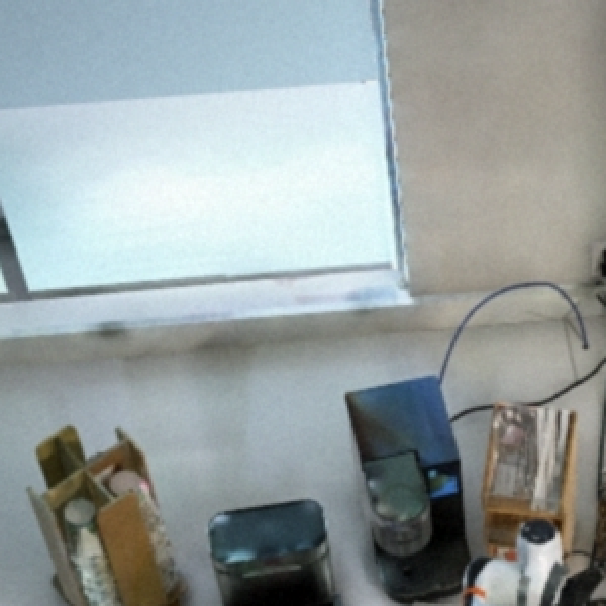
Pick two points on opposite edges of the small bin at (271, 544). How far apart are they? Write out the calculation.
True size ~ 24.1 cm
Edges: (214, 566), (331, 547)
Size in the image = sqrt((331 - 214)**2 + (566 - 547)**2) = 119 px
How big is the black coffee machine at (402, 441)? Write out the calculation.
True size ~ 35.6 cm
Edges: (390, 384), (424, 546)
Size in the image = sqrt((424 - 390)**2 + (546 - 384)**2) = 166 px
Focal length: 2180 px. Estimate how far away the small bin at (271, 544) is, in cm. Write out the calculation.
Distance = focal length * true size / size in the image = 2180 * 24.1 / 119 = 441.5 cm
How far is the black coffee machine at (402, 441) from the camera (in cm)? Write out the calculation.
Distance = focal length * true size / size in the image = 2180 * 35.6 / 166 = 467.5 cm
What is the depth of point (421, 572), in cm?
464.2
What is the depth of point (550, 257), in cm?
491.1
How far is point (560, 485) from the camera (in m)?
4.435
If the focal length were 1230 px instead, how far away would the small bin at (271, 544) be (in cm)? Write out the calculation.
Distance = focal length * true size / size in the image = 1230 * 24.1 / 119 = 249.1 cm
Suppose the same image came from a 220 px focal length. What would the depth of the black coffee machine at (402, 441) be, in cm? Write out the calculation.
Distance = focal length * true size / size in the image = 220 * 35.6 / 166 = 47.2 cm
